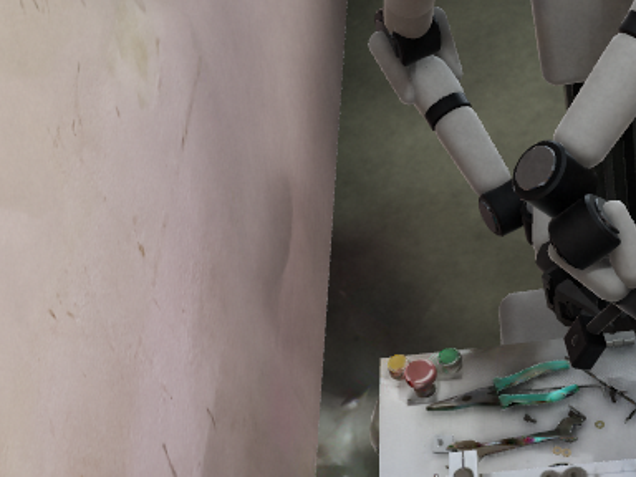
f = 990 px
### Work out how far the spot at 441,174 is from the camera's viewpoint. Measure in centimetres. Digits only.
270

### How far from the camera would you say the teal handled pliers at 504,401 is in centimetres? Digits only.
114

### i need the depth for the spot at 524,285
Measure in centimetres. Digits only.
234

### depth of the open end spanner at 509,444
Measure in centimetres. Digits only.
111

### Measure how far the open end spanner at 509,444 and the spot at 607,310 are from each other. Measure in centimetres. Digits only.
22

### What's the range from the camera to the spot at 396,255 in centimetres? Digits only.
253

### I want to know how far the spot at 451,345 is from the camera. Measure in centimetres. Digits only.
228

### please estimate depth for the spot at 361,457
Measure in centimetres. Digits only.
213

